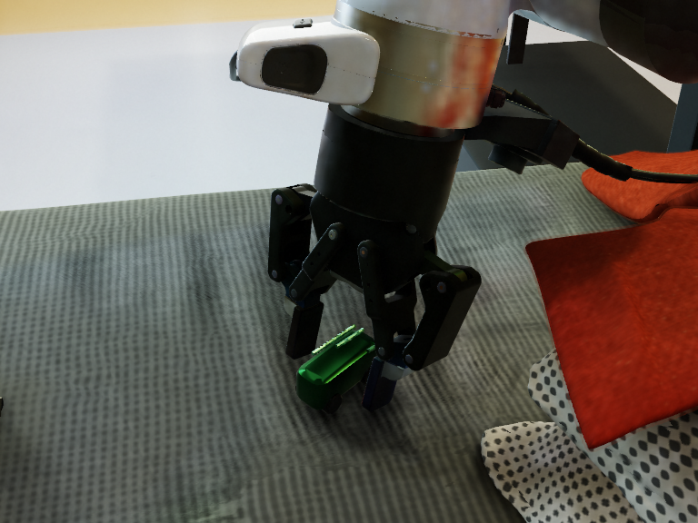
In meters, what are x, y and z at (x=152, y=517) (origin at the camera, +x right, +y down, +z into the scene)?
(-0.107, 0.139, 0.434)

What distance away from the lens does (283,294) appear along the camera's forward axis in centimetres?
57.9

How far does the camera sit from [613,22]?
366mm

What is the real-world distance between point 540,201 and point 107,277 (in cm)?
36.5

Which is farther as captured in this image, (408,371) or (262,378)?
(262,378)

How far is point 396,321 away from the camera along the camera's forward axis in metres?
0.453

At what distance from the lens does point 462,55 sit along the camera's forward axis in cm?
37.7

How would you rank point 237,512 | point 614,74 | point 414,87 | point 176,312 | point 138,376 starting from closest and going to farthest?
point 414,87
point 237,512
point 138,376
point 176,312
point 614,74

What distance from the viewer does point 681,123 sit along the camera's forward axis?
1023 millimetres

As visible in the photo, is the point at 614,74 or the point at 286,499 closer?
the point at 286,499

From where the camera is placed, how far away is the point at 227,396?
50.5 cm

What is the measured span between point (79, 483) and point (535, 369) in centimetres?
26.3

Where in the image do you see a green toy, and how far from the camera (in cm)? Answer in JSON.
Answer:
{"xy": [326, 381], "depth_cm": 47.2}

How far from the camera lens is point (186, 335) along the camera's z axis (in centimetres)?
54.3

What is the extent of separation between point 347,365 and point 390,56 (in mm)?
193

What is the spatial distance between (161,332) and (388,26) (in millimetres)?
275

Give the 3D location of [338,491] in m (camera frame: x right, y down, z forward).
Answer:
(-0.006, 0.128, 0.445)

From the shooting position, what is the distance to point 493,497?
1.452 ft
